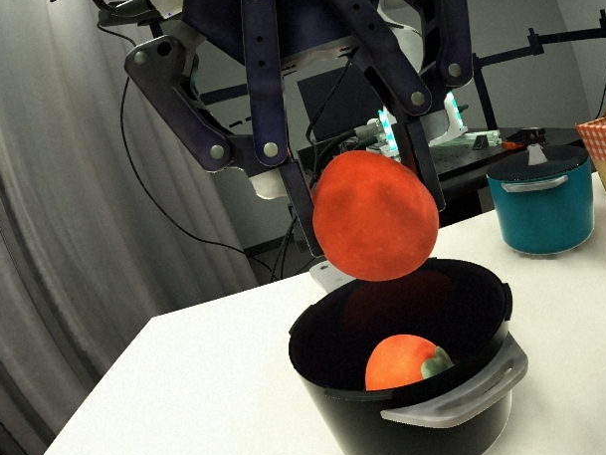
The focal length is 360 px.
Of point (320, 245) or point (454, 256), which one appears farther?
point (454, 256)

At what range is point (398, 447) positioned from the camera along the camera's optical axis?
0.442ft

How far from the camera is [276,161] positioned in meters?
0.126

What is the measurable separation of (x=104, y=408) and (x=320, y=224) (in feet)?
1.139

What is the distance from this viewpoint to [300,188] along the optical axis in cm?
13.1

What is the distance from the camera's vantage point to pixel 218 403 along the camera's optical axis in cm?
27.8

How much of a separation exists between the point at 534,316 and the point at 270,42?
25.7 cm

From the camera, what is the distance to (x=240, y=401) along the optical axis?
272 millimetres

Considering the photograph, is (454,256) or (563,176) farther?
(454,256)

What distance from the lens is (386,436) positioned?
13.4 cm

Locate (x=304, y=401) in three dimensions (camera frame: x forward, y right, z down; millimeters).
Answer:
(248, 1, 129)

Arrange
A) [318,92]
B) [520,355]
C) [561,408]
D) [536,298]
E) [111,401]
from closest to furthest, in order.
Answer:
[520,355] → [561,408] → [536,298] → [111,401] → [318,92]

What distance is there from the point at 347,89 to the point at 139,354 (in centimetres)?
110.1

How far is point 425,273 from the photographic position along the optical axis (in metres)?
0.218

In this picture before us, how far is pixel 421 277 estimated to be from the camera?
220 millimetres

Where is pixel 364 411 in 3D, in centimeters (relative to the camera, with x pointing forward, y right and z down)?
(13.1, 2.4, 7.4)

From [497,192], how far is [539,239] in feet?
0.204
